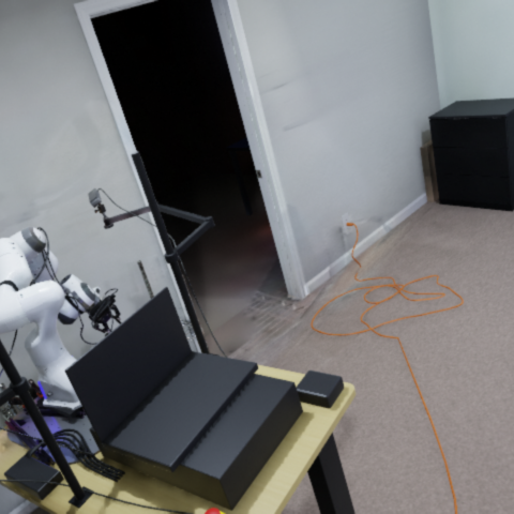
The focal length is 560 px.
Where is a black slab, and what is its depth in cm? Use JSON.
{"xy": [150, 391], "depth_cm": 159.4}
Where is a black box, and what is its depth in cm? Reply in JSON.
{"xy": [245, 419], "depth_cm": 141.6}
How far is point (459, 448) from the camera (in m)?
2.383
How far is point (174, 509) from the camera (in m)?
1.361
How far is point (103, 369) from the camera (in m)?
1.457
